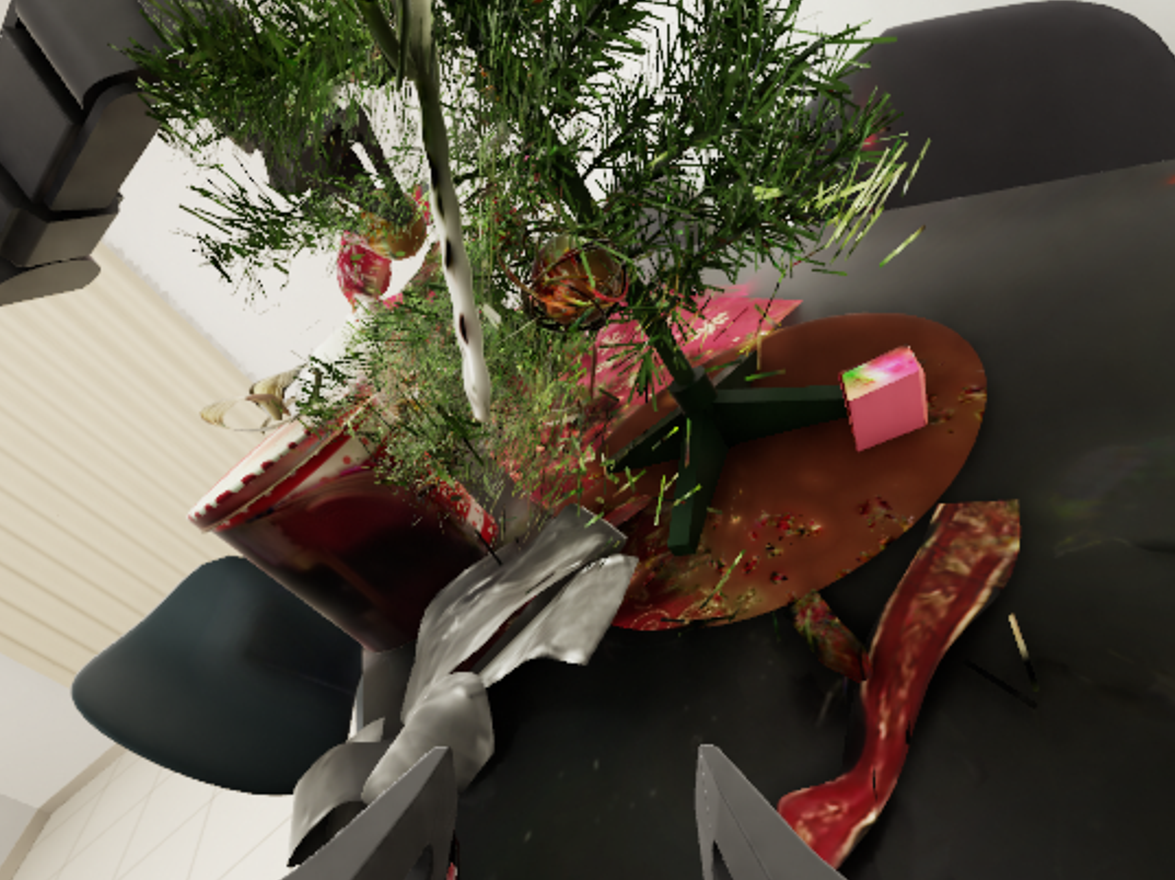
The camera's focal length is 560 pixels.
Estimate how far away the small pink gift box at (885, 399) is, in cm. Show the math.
Real size ≈ 4.3 cm
Endpoints: (869, 359), (900, 435)
Size in pixels = √((900 - 869)² + (435 - 359)²) = 82 px
Distance = focal length · real size / size in pixels = 560 · 4.3 / 82 = 29.4 cm
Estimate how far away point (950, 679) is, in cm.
19.6
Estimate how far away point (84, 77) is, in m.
0.356
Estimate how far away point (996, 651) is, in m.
0.195
